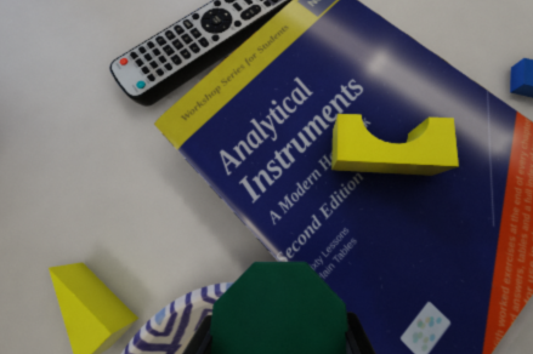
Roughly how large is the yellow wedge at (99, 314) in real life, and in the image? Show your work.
Actual span: about 6.2 cm
Edge pixels: (84, 264), (109, 348)
Span in pixels = sqrt((109 - 84)^2 + (348 - 264)^2) = 88 px
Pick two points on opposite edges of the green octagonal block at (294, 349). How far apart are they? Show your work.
Actual span: about 3.7 cm
Edge pixels: (211, 349), (346, 349)
Span in pixels = 346 - 211 = 135 px
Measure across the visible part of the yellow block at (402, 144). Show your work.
Actual span: about 6.4 cm
Edge pixels: (332, 142), (456, 147)
Span in pixels = sqrt((456 - 332)^2 + (147 - 142)^2) = 124 px
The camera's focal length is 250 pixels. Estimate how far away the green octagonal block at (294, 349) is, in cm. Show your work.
Depth = focal length * actual span / span in pixels = 250 * 3.7 / 135 = 6.9 cm
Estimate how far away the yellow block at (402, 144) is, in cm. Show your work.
Depth = focal length * actual span / span in pixels = 250 * 6.4 / 124 = 12.9 cm
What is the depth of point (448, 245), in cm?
14.8
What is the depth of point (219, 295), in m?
0.15
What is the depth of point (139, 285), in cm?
18.9
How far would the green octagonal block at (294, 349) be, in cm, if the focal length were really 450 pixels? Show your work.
Depth = focal length * actual span / span in pixels = 450 * 3.7 / 135 = 12.3 cm
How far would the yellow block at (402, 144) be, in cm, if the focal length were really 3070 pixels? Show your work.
Depth = focal length * actual span / span in pixels = 3070 * 6.4 / 124 = 158.5 cm
